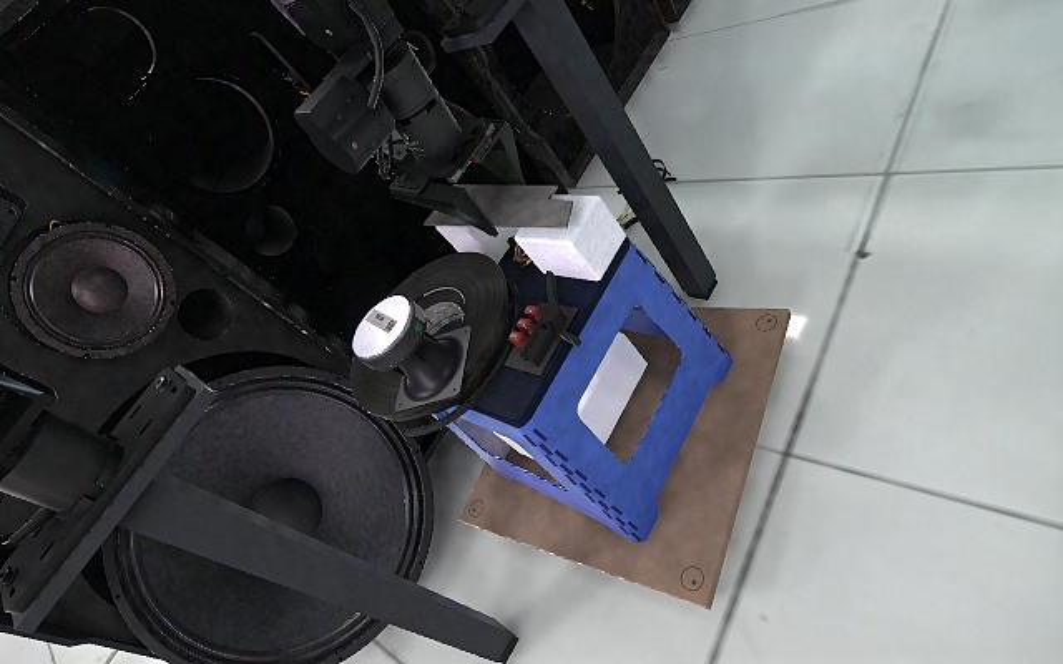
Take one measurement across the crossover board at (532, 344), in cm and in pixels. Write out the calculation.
True size ≈ 8.0 cm
Opposite edges: (518, 370), (556, 304)
Apparent size = √((556 − 518)² + (370 − 304)²) = 76 px
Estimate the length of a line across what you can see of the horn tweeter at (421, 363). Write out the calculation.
True size ≈ 12.2 cm
Opposite edges: (355, 332), (463, 382)
Apparent size = √((463 − 355)² + (382 − 332)²) = 119 px
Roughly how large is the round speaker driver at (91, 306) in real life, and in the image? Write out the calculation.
True size ≈ 16.6 cm
Opposite edges: (90, 358), (95, 222)
Apparent size = √((95 − 90)² + (358 − 222)²) = 136 px
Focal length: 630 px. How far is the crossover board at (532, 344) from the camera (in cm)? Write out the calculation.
Distance = focal length × true size ÷ apparent size = 630 × 8.0 ÷ 76 = 66.3 cm
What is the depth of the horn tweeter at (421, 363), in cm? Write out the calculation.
Distance = focal length × true size ÷ apparent size = 630 × 12.2 ÷ 119 = 64.6 cm
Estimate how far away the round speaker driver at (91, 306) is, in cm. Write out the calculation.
Distance = focal length × true size ÷ apparent size = 630 × 16.6 ÷ 136 = 76.9 cm
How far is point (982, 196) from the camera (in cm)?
87.1
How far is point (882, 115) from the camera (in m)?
1.052
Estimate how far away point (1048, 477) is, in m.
0.653
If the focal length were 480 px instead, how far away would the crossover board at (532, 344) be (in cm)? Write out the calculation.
Distance = focal length × true size ÷ apparent size = 480 × 8.0 ÷ 76 = 50.5 cm
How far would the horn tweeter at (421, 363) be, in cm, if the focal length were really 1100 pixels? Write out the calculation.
Distance = focal length × true size ÷ apparent size = 1100 × 12.2 ÷ 119 = 112.8 cm
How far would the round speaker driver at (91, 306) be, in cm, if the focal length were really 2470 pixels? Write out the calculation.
Distance = focal length × true size ÷ apparent size = 2470 × 16.6 ÷ 136 = 301.5 cm
